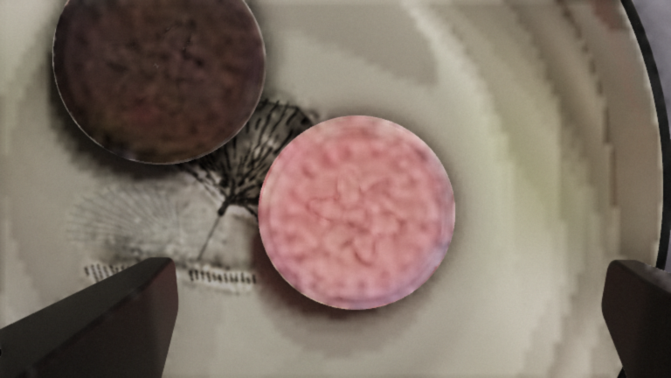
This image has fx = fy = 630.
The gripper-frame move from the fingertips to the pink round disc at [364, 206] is 0.3 centimeters left, 0.1 centimeters up and 3.6 centimeters forward.
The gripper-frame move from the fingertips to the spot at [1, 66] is 8.6 centimeters left, 3.1 centimeters up and 4.6 centimeters forward.
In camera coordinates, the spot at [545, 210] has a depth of 14.4 centimeters.
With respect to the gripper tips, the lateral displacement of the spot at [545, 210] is 3.8 centimeters right.
